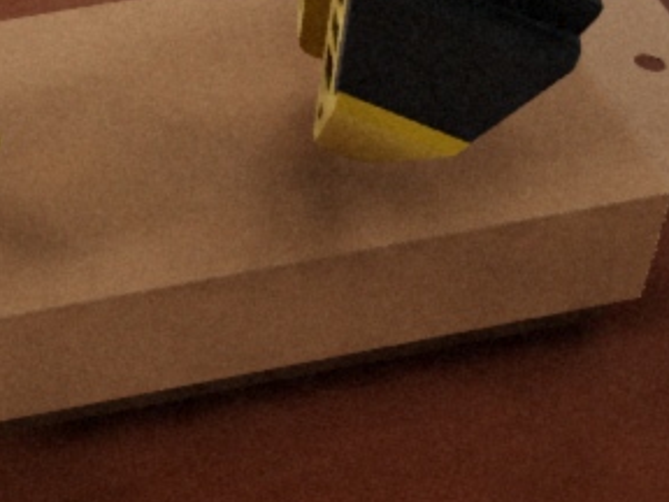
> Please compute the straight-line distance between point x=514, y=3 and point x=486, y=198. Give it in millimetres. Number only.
60
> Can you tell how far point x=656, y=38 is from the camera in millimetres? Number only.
843
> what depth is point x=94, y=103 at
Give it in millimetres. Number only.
808
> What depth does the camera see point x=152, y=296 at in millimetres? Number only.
747
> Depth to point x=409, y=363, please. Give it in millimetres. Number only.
809
